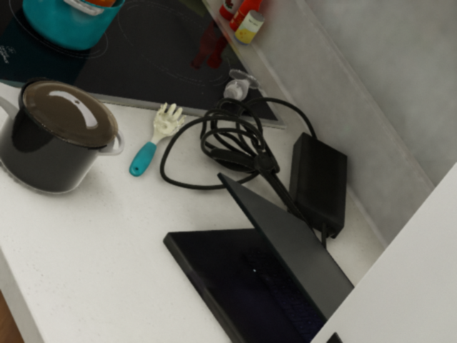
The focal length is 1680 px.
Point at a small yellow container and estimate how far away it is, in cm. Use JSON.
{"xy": [240, 36], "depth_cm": 239.7}
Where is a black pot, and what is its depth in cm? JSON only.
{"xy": [18, 154], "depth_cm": 184.3}
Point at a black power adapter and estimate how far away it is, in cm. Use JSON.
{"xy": [316, 201], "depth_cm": 212.4}
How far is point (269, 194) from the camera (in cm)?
212.9
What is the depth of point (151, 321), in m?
1.80
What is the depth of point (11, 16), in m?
2.12
